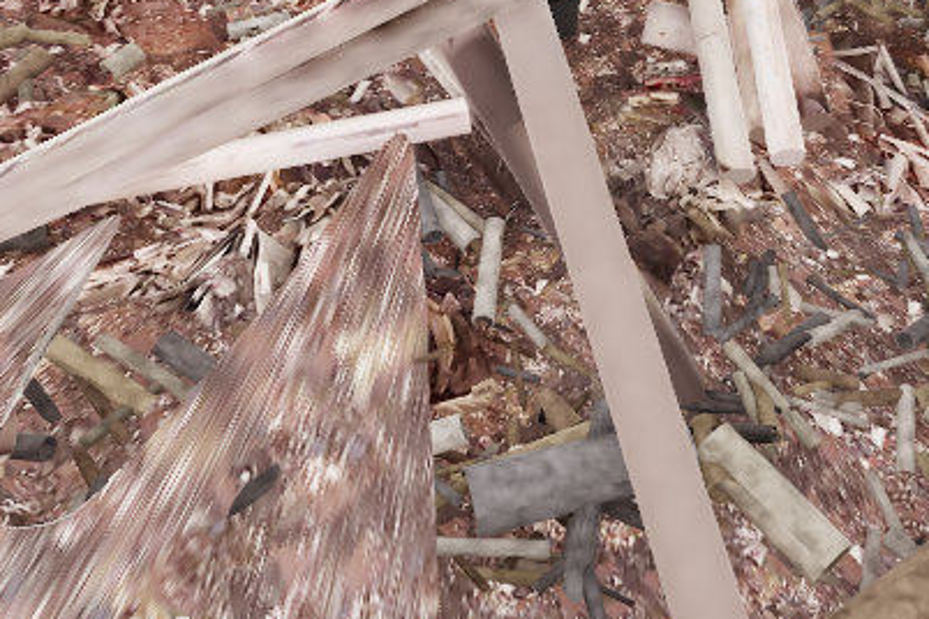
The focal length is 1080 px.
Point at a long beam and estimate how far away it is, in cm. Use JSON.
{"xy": [694, 594], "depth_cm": 157.7}
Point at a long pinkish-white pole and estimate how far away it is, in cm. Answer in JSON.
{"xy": [775, 56], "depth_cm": 232.7}
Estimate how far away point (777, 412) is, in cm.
190.2
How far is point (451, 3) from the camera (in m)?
1.926
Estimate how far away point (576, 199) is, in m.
1.859
